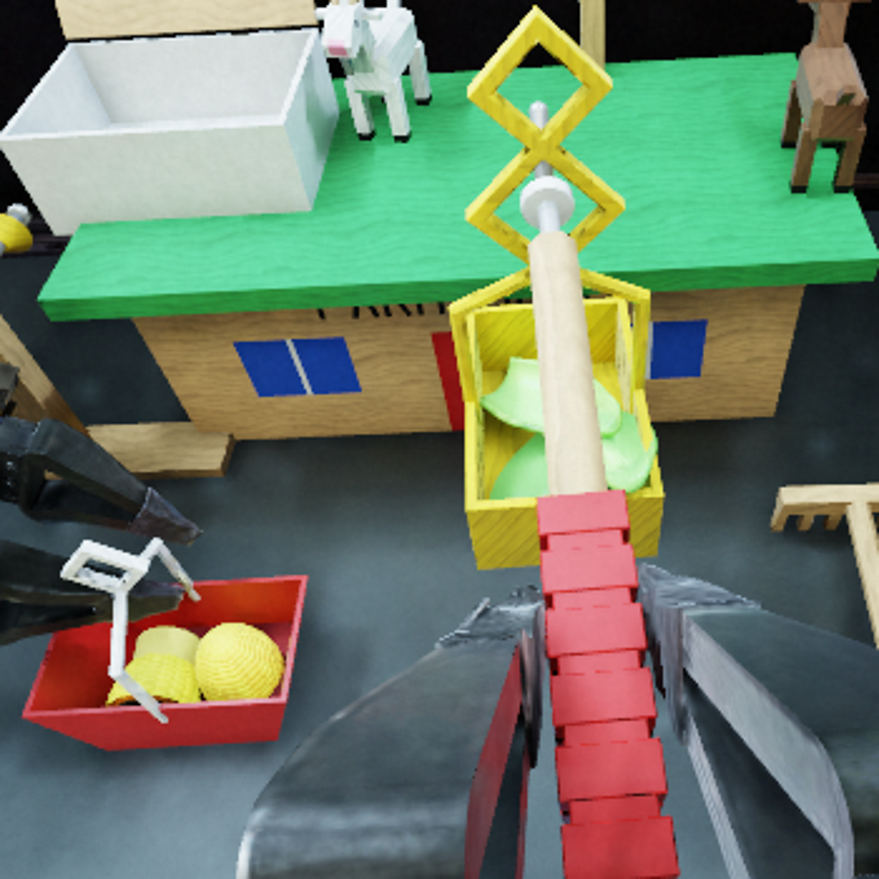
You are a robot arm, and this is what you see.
TCP lateral offset to the white goat at (377,33)	7.4 cm to the left.
TCP lateral offset to the bucket at (53,699)	22.0 cm to the left.
TCP lateral offset to the brown goat at (819,76)	11.6 cm to the right.
TCP lateral offset to the rake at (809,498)	13.3 cm to the right.
TCP lateral offset to the basket at (496,347)	2.0 cm to the left.
wrist cam up-down from the gripper axis to the brown goat at (819,76)	7.6 cm up.
